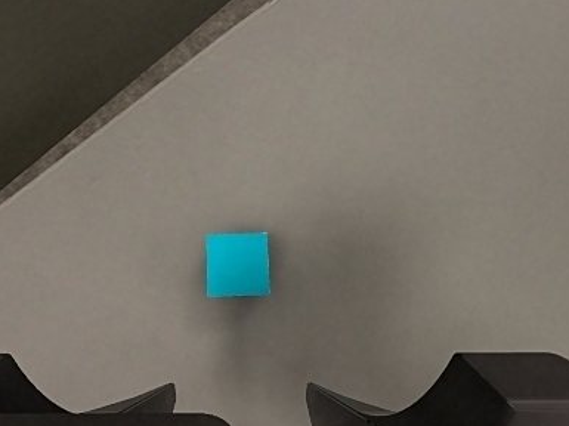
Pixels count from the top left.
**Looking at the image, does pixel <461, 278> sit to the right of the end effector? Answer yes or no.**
Yes

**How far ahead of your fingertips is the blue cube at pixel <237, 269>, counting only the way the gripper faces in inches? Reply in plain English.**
The approach depth from the fingertips to the blue cube at pixel <237, 269> is about 1.9 inches.

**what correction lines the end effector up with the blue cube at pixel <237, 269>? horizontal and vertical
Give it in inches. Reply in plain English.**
To point right at the blue cube at pixel <237, 269>, I need to shift 0.1 inches left and 1.8 inches up.

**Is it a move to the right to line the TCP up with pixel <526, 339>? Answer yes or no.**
Yes

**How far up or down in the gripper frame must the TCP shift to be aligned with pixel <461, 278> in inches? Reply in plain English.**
In gripper coordinates, the vertical delta from the gripper's pointing axis to pixel <461, 278> is 0.7 inches up.

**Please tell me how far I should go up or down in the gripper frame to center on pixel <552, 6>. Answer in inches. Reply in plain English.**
The up/down move of the end effector in its own frame that lines it up with pixel <552, 6> is 9.4 inches up.

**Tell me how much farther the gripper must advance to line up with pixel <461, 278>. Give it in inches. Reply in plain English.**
In the pointing direction, the distance still to close between the jaws and pixel <461, 278> is 3.3 inches.

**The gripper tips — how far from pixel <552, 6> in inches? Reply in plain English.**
Right now, pixel <552, 6> is 17.1 inches from the gripper tips.

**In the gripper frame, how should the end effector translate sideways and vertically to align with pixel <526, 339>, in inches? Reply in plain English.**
The alignment correction needed for pixel <526, 339> in gripper coordinates is 8.8 inches right and 1.0 inches down.

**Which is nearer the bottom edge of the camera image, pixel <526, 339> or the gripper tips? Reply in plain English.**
The gripper tips are nearer the bottom of the camera image than pixel <526, 339>.

